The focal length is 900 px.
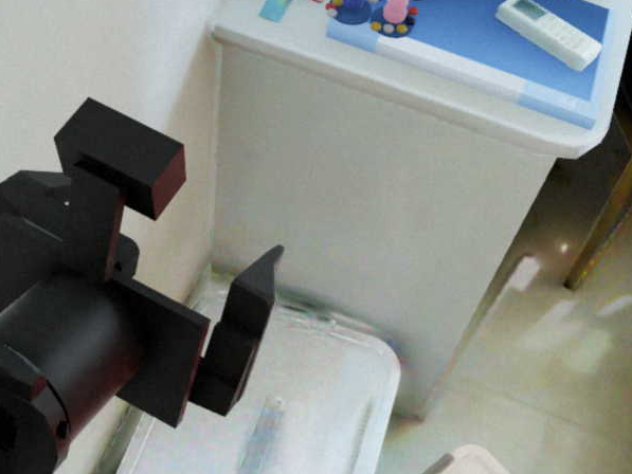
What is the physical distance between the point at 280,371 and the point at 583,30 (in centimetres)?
64.6

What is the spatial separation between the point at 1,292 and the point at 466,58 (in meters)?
0.704

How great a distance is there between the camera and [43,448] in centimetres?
33.3

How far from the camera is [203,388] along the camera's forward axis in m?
0.408

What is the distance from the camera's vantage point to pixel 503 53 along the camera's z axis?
3.309 ft

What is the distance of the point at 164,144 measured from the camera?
331 mm

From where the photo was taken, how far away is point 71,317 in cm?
35.4

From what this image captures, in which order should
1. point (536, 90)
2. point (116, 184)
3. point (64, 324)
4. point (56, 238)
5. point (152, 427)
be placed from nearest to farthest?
point (116, 184)
point (64, 324)
point (56, 238)
point (536, 90)
point (152, 427)

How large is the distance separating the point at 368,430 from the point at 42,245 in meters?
0.990

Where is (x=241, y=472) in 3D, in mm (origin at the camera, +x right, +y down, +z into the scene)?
(-103, 327, 1245)

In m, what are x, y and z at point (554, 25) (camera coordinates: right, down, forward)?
(0.271, -0.240, 1.021)

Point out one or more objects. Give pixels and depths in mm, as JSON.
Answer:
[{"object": "white remote control", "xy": [519, 10], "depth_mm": 1029}, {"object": "small white lidded box", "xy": [444, 462], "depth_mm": 1393}]

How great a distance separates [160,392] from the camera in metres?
0.394

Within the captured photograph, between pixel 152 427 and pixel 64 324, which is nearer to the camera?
pixel 64 324

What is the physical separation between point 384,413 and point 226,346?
959mm

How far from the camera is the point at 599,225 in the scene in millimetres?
1643

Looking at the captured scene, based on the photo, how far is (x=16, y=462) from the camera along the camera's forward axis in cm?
34.5

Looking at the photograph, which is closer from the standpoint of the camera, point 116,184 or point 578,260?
point 116,184
